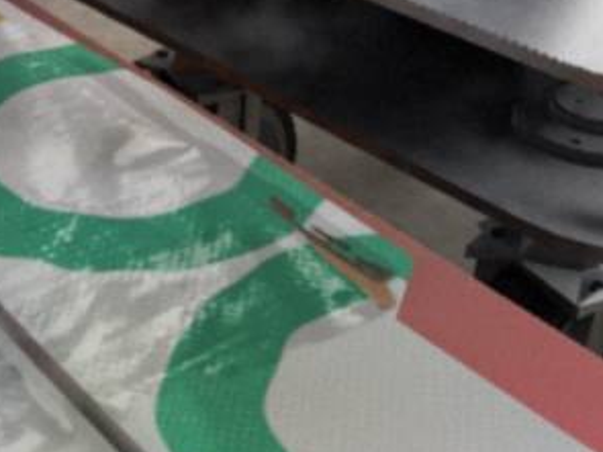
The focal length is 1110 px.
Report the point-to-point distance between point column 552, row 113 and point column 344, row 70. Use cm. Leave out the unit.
12.4
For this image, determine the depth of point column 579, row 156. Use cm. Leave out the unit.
58.4
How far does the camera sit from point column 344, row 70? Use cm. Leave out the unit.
66.1
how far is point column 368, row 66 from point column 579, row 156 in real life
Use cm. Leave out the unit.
14.4
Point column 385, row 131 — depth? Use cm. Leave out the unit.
60.3
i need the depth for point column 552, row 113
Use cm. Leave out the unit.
60.9
